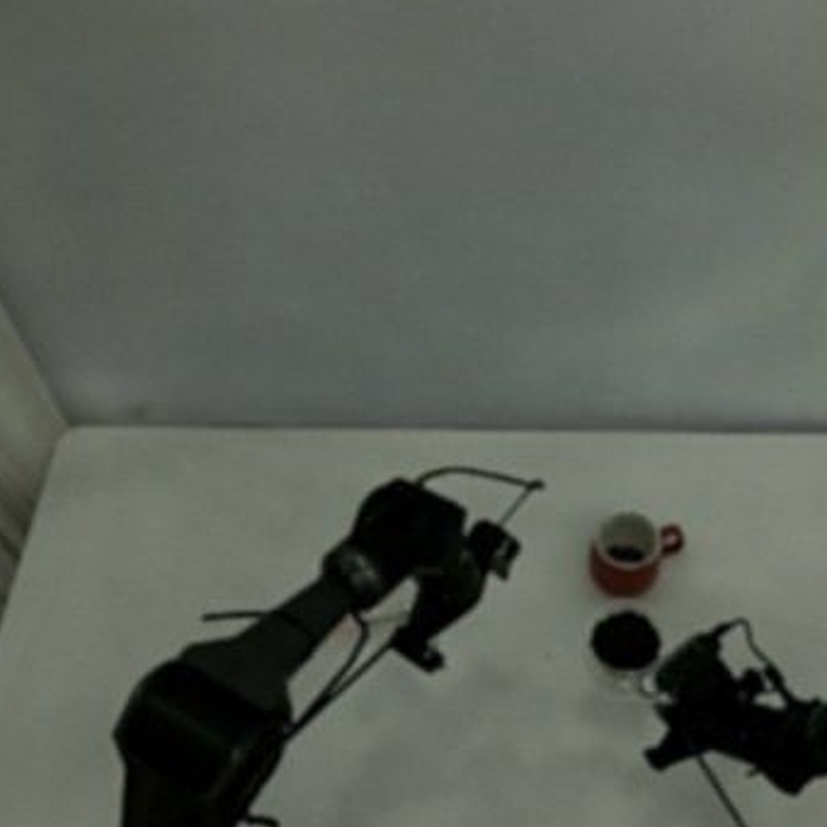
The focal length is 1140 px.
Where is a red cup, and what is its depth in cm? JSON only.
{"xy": [636, 525], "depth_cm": 145.2}
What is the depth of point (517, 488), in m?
1.553
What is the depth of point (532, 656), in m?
1.407
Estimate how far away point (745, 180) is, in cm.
125.1
